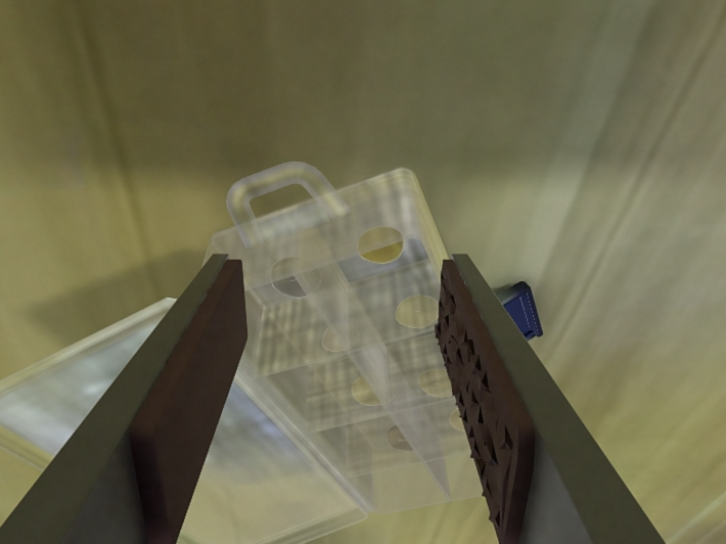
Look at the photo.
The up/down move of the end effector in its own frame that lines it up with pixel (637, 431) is 11 cm down.
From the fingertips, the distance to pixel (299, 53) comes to 6 cm.
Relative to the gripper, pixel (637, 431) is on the right.
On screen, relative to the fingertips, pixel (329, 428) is lower.
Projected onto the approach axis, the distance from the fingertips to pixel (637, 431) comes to 8 cm.
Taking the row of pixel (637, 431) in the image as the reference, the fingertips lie above it.
